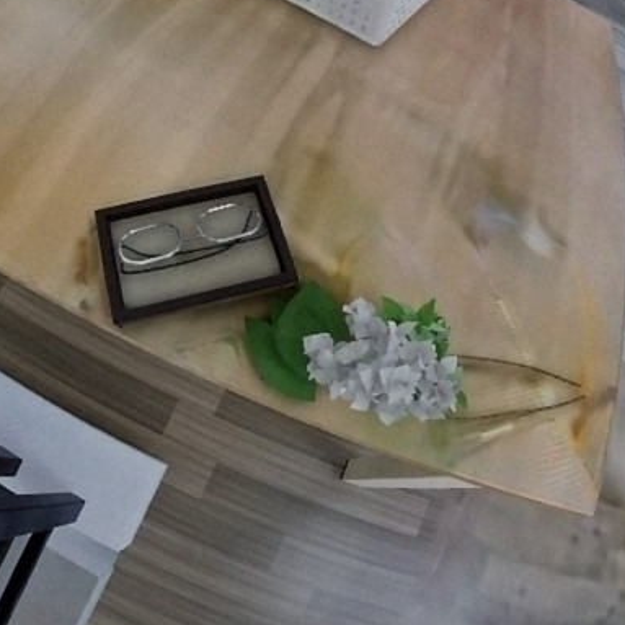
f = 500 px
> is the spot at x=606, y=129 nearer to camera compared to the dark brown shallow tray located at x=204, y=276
No
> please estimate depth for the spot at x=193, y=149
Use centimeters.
~43.8 cm
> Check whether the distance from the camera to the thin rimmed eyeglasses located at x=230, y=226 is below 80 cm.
Yes
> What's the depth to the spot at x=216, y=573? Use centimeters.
~97.2 cm
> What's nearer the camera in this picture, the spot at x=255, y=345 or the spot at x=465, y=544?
The spot at x=255, y=345
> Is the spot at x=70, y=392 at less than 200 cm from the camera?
Yes
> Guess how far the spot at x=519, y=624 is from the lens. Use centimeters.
~102.3 cm
